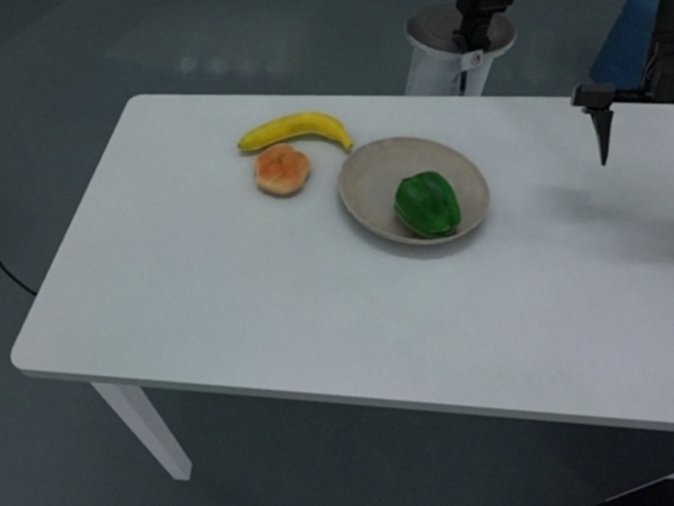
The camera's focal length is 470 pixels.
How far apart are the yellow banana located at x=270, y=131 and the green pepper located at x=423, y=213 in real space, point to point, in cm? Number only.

30.0

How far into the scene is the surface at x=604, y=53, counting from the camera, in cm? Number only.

221.9

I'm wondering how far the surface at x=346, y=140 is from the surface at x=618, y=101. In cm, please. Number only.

36.1

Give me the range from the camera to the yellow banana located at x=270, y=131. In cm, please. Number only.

76.9

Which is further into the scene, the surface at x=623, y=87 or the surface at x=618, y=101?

surface at x=623, y=87

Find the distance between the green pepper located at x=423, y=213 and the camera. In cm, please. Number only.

64.3

